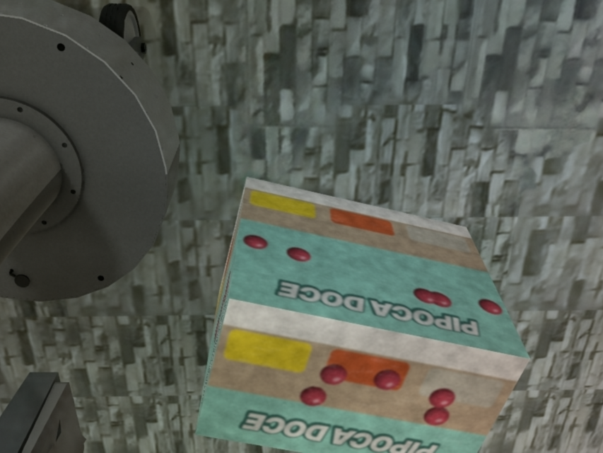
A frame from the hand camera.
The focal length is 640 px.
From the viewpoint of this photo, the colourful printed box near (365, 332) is 1108 millimetres away.
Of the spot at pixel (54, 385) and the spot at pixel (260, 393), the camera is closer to the spot at pixel (54, 385).
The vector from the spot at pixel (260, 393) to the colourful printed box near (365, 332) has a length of 233 millimetres.
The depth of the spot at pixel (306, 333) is 1107 millimetres.
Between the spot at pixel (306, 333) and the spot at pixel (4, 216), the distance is 515 millimetres.
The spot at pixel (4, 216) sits 900 millimetres from the camera.
